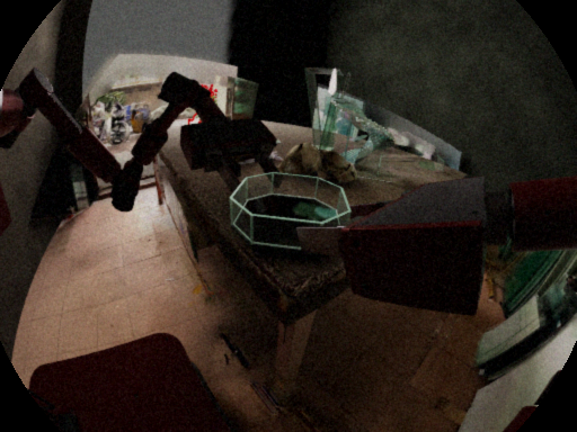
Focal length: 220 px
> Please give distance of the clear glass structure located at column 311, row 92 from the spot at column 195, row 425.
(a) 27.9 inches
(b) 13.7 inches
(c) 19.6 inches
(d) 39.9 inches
d
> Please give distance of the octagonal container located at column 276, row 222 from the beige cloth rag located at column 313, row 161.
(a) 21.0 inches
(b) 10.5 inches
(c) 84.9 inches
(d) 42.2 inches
b
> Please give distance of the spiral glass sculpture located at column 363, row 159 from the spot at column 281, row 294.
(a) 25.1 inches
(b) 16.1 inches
b
